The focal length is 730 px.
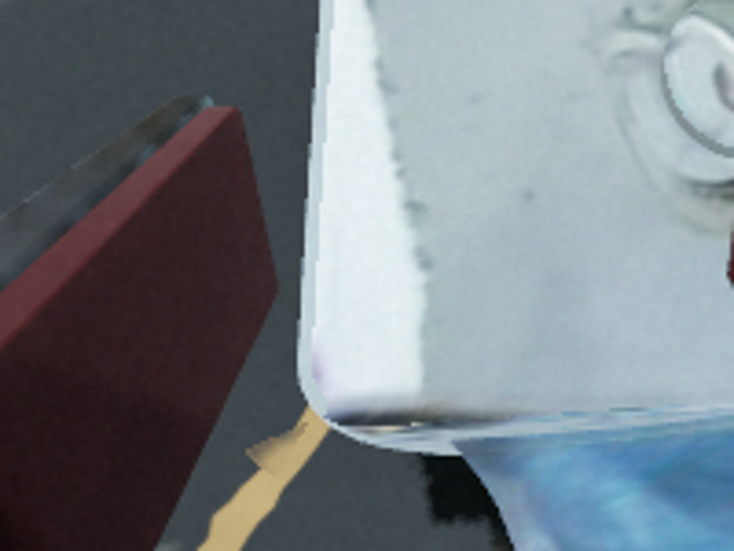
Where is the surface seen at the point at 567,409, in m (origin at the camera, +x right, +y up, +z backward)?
(0.037, -0.024, -0.127)

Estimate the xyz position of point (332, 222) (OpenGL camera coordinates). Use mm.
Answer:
(-5, 10, -137)

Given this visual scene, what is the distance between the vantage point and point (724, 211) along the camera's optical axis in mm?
115

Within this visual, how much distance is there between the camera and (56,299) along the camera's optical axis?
46mm

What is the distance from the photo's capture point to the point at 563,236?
12.0cm

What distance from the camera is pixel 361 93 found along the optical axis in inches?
5.40

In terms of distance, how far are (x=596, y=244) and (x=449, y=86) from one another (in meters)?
0.039

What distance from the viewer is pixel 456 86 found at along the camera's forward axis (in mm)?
129

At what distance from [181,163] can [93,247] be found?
0.046 ft

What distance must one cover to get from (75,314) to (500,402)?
0.302 feet

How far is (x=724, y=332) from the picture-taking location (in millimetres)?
117

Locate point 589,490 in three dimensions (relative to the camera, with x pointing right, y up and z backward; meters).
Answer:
(0.052, -0.050, -0.163)

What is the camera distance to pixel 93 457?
4.9 cm

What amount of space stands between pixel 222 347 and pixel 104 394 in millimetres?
19

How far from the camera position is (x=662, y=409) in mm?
126

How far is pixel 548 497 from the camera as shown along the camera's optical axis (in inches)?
6.56
